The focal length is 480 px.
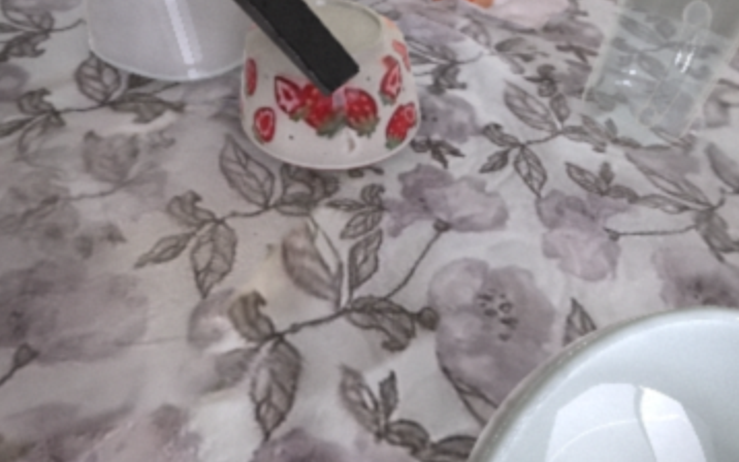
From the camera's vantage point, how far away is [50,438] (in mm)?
200

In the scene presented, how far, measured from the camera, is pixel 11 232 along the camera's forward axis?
0.27 metres

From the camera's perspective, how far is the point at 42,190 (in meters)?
0.29

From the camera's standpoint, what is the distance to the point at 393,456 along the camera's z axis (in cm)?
18.8

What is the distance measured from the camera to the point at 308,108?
27.2cm

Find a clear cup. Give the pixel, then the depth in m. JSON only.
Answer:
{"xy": [651, 62], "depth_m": 0.272}

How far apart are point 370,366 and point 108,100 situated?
250 mm

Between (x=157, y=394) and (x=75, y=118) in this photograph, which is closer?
(x=157, y=394)

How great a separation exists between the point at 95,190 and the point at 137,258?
0.187ft

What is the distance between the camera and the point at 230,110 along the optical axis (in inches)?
13.13

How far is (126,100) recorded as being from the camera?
0.34m

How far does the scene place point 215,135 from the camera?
31.7cm

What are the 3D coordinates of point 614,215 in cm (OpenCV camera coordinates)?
(14.9, -0.9, 27.0)

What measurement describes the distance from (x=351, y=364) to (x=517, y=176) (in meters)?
0.16

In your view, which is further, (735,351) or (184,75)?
(184,75)

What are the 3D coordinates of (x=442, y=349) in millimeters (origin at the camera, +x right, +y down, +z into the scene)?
(36, 55, 217)

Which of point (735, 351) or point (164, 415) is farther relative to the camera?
point (164, 415)

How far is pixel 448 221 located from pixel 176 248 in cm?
14.1
